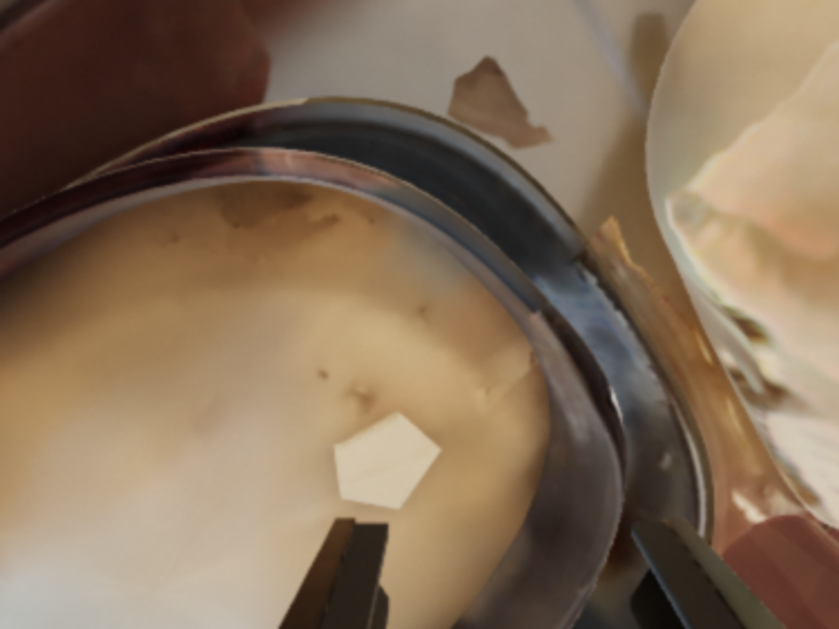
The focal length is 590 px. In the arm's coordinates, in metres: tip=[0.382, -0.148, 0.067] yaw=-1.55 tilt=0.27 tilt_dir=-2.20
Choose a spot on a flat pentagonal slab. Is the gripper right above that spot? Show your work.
Flat pentagonal slab: pixel (378, 471)
Spot straight below the gripper: (427, 373)
Gap right in the image ≈ -0.022 m
Gap up in the image ≈ -0.032 m
Image right, in the arm's axes = (cos(yaw), sin(yaw)) = (cos(-1.55), sin(-1.55)) = (0.021, -1.000)
Image up, in the arm's axes = (-sin(yaw), cos(yaw)) = (1.000, 0.021)
Move = gap right × image right + gap up × image up = -0.022 × (0.021, -1.000) + (-0.032) × (1.000, 0.021) = (-0.032, 0.021) m
Target = tip + move = (0.382, -0.148) + (-0.032, 0.021) = (0.350, -0.127) m
Length of the move = √((-0.032)² + 0.021²) = 0.038 m
Lined up (within 0.02 m)? 0.038 ≥ 0.02, so no
